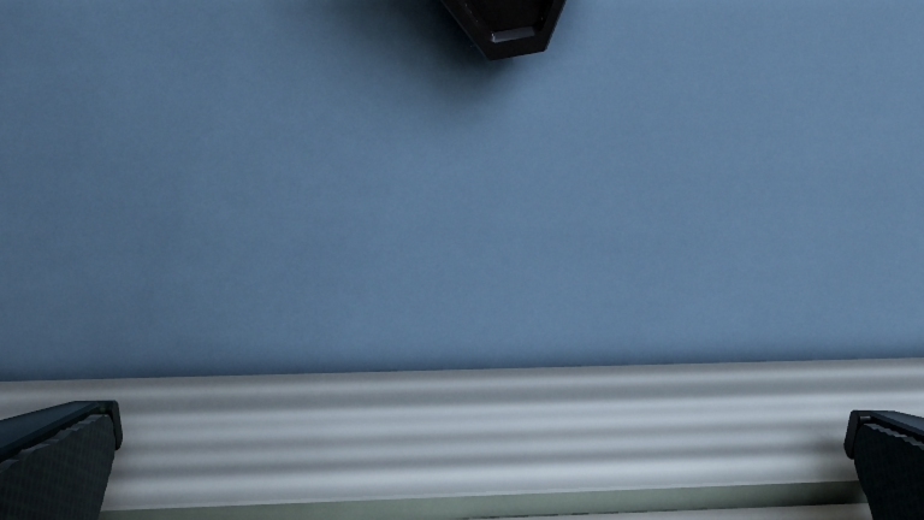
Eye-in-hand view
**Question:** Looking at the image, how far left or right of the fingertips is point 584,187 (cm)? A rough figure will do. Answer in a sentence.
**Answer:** The horizontal offset in the image from the tool tip to point 584,187 is 1 centimeter right.

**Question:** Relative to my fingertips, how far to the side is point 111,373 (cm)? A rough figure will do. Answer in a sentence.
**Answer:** Taken left-right from the claw, point 111,373 is located 5 centimeters left.

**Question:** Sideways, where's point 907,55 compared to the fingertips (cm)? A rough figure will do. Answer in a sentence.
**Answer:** I need to move sideways to line up with point 907,55, and the move is 4 centimeters right.

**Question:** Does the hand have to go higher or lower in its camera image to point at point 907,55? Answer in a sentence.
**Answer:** In the camera picture, the vertical way to aim at point 907,55 is up.

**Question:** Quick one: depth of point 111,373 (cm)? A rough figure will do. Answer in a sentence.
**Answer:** Relative to the camera, point 111,373 sits at a depth of 12 centimeters.

